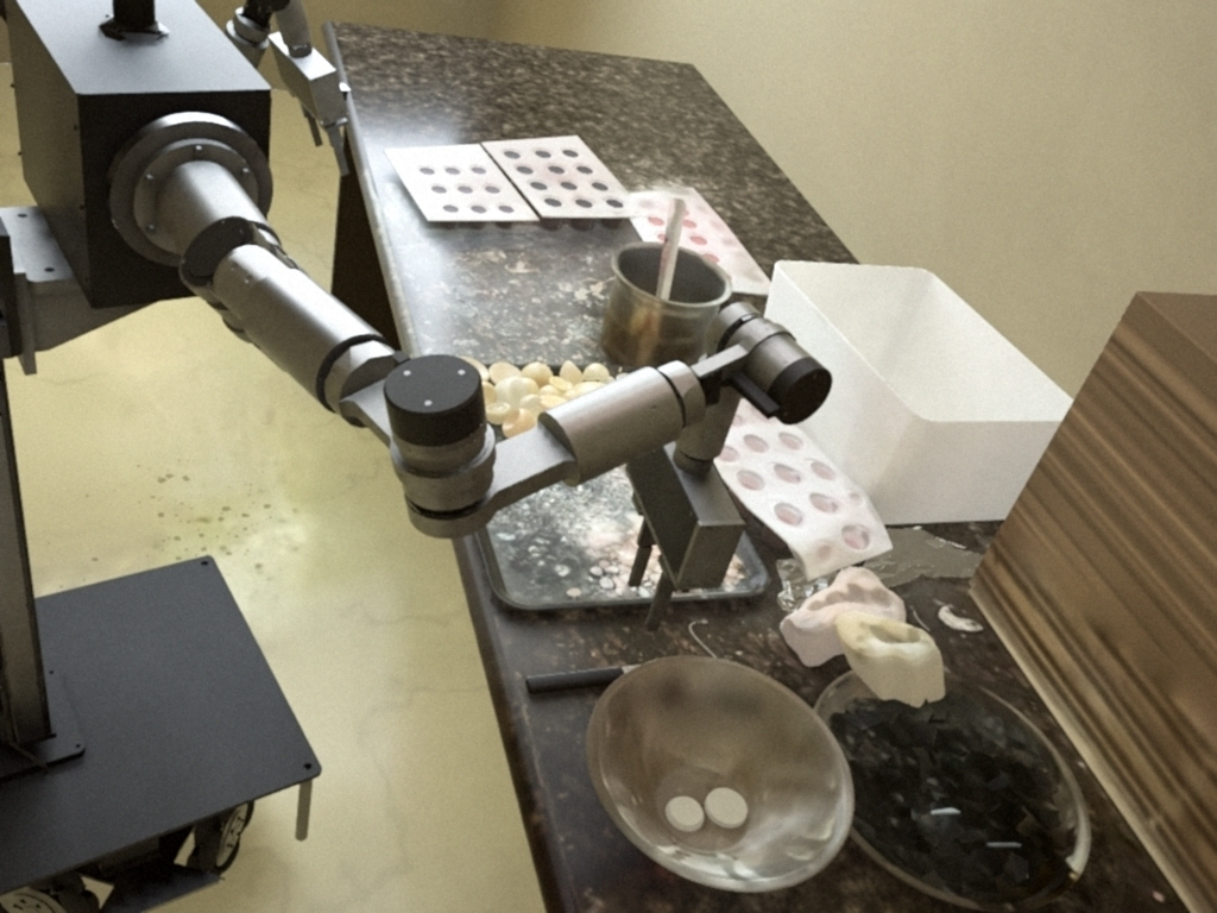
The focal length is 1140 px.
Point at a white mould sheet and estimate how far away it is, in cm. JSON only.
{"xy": [468, 178], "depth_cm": 188.1}
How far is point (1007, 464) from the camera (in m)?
1.419
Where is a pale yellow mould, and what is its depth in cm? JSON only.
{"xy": [908, 654], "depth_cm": 116.3}
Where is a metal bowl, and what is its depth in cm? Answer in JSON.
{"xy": [735, 731], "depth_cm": 109.0}
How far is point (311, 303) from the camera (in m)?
0.829
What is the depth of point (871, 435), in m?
1.403
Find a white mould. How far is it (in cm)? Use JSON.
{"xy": [586, 183], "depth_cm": 194.7}
